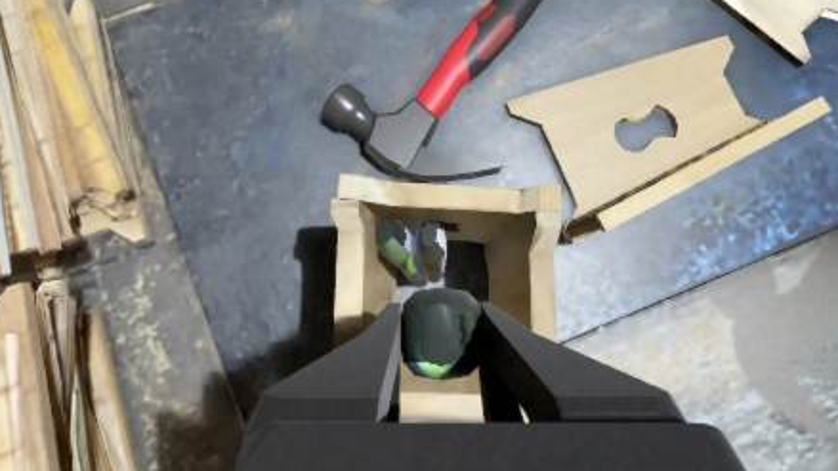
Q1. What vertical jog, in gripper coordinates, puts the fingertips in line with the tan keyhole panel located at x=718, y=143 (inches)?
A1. The up/down offset of the tan keyhole panel located at x=718, y=143 from the tool axis, in the gripper's own frame, is 1.8 inches down.

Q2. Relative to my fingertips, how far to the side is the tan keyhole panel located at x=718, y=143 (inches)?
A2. Maybe 7.8 inches right.

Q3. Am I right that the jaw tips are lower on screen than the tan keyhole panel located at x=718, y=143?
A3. Yes.

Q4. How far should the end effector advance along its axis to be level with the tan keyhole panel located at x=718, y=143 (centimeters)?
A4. The tan keyhole panel located at x=718, y=143 is 27.3 centimeters ahead.

